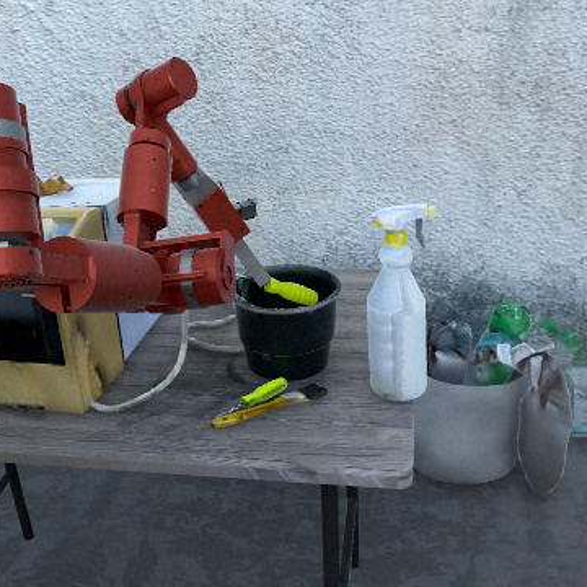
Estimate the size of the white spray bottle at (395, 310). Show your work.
Physical size ~ 22.0 cm
Opposite edges: (394, 246), (398, 400)
Size in pixels = sqrt((398 - 394)**2 + (400 - 246)**2) = 154 px
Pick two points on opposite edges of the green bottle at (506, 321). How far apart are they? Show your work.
Physical size ~ 9.2 cm
Opposite edges: (491, 316), (529, 330)
Size in pixels = sqrt((529 - 491)**2 + (330 - 316)**2) = 40 px
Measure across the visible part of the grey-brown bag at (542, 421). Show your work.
Physical size ~ 34.1 cm
Opposite edges: (526, 342), (556, 484)
Size in pixels = sqrt((556 - 526)**2 + (484 - 342)**2) = 145 px
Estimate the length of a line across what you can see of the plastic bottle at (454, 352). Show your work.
Physical size ~ 9.3 cm
Opposite edges: (428, 348), (469, 355)
Size in pixels = sqrt((469 - 428)**2 + (355 - 348)**2) = 42 px
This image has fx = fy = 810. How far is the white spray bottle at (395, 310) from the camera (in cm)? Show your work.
Depth = focal length * physical size / size in pixels = 810 * 22.0 / 154 = 115.7 cm
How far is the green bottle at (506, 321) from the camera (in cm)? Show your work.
Depth = focal length * physical size / size in pixels = 810 * 9.2 / 40 = 186.3 cm
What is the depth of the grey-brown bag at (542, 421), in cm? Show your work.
Depth = focal length * physical size / size in pixels = 810 * 34.1 / 145 = 190.5 cm
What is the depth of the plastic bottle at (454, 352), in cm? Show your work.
Depth = focal length * physical size / size in pixels = 810 * 9.3 / 42 = 179.4 cm
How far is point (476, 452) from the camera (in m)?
1.90
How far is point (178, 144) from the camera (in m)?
1.05
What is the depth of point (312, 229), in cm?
209.5
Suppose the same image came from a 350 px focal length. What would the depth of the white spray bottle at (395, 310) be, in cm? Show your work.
Depth = focal length * physical size / size in pixels = 350 * 22.0 / 154 = 50.0 cm
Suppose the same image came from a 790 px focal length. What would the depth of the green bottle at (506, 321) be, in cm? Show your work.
Depth = focal length * physical size / size in pixels = 790 * 9.2 / 40 = 181.7 cm
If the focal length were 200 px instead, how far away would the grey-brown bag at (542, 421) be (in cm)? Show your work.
Depth = focal length * physical size / size in pixels = 200 * 34.1 / 145 = 47.0 cm
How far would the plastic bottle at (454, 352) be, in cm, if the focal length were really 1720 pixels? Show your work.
Depth = focal length * physical size / size in pixels = 1720 * 9.3 / 42 = 380.9 cm
